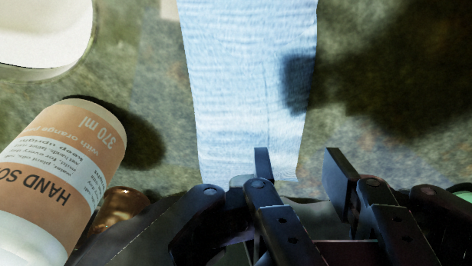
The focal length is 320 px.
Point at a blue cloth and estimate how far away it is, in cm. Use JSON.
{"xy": [220, 20], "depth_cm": 18.5}
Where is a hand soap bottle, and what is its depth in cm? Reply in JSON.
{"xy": [32, 217], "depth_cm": 16.9}
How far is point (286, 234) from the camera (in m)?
0.089
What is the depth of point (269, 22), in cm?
18.3
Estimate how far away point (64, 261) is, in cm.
18.7
